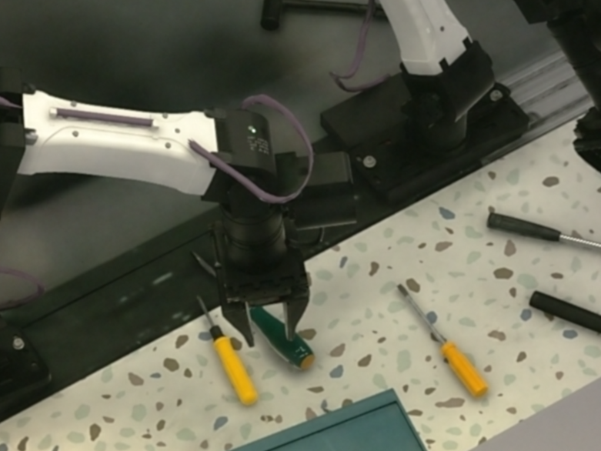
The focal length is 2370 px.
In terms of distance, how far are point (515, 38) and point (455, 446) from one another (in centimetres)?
55.2

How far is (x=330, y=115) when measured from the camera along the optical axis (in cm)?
264.4

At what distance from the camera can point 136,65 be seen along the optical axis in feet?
8.921

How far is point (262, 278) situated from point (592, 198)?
48.1 centimetres

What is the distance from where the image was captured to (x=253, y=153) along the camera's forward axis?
214.7 cm

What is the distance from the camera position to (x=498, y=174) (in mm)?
2623

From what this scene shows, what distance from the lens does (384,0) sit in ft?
8.104

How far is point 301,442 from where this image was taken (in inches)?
88.06

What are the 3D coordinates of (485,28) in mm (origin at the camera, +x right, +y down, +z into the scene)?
(215, -229, 2744)

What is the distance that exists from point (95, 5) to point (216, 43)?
0.155 meters

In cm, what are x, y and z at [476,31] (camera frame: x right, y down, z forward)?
(20.4, -22.4, 274.1)

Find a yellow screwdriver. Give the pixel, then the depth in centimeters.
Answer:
(476, 385), 244.0 centimeters

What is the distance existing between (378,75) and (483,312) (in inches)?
13.49

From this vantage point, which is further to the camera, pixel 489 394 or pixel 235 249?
pixel 489 394

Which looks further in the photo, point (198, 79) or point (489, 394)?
point (198, 79)

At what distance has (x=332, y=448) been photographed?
223.2 centimetres

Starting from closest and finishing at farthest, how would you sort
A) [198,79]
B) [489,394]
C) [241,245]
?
[241,245]
[489,394]
[198,79]

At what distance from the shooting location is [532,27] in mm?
2744
